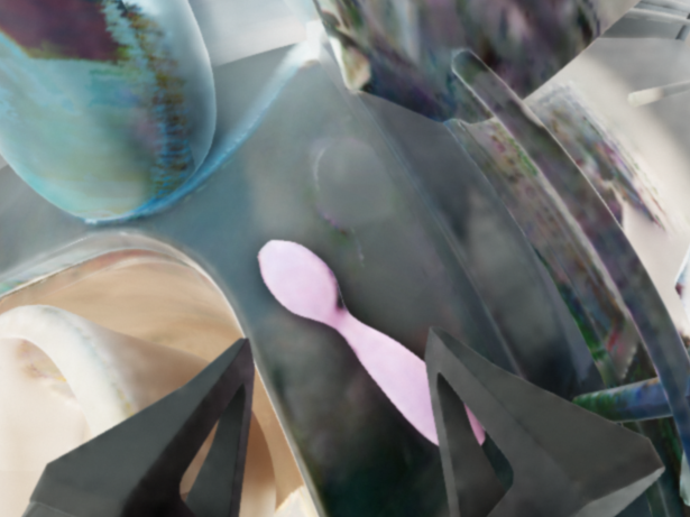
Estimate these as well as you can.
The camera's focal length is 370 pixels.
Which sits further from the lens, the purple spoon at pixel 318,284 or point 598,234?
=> The purple spoon at pixel 318,284 sits farther back.
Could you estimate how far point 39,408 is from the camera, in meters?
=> Roughly 0.205 m from the viewpoint.
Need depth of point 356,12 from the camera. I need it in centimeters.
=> 11.4 cm or so.
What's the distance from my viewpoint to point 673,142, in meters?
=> Depth: 0.158 m.
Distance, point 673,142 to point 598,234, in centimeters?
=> About 18.0 cm, straight-line.
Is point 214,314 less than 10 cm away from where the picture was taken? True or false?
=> false
